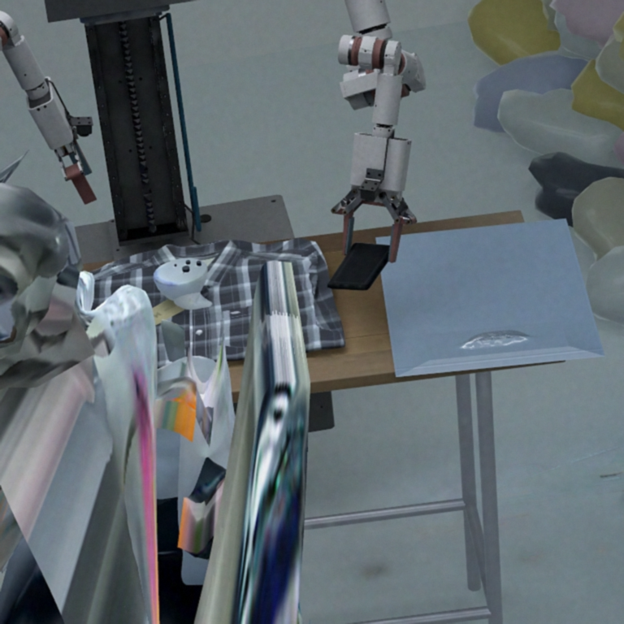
Can you tell me whether the black phone seen at (357, 265) or pixel (136, 495) is closer to the camera? -> pixel (136, 495)
Along the viewing direction, how far away is pixel (393, 226) (m)? -> 3.51
depth from camera for pixel (555, 122)
Use m. -> 5.27
Please tell me the depth of pixel (107, 431) as seen from the camera. Use m. -> 2.46
What's the z-distance of pixel (291, 405) from the camera (m)? -> 2.59
What distance is pixel (294, 311) from the camera at (m)? -> 2.74
What's the z-distance of pixel (618, 93) from the camera (m)? -> 5.26
